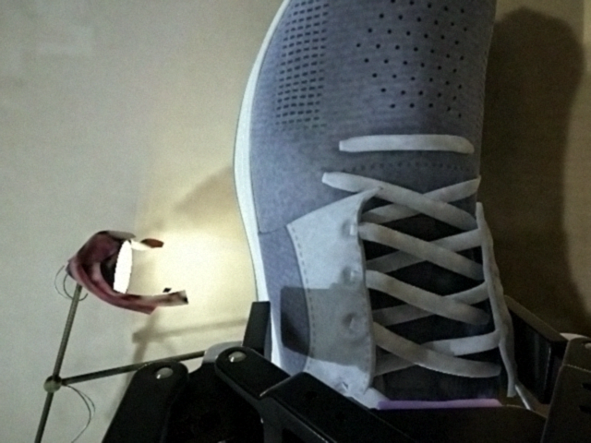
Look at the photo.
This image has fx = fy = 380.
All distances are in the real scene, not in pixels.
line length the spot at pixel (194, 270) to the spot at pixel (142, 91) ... 0.73 m.
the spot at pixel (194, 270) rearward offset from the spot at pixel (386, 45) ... 1.49 m.
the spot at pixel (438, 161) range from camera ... 0.13 m.
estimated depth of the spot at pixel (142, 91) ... 1.44 m.
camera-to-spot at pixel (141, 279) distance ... 1.54 m.
